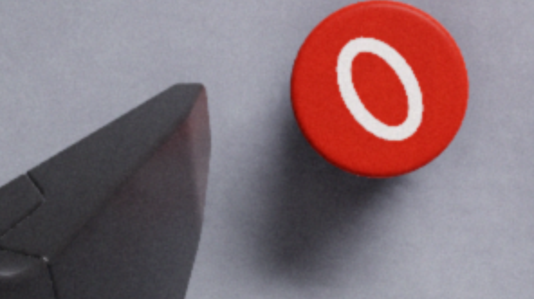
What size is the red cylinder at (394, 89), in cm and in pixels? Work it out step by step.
True size ≈ 2.8 cm
Edge pixels: (290, 89), (468, 89)
Apparent size = 468 - 290 = 178 px
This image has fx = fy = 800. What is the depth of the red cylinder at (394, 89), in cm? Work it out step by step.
Depth = focal length · true size / apparent size = 800 · 2.8 / 178 = 12.6 cm
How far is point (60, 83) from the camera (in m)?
0.156
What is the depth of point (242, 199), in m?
0.155
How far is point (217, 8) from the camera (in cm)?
15.5
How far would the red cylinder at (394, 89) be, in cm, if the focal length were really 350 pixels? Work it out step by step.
Depth = focal length · true size / apparent size = 350 · 2.8 / 178 = 5.5 cm
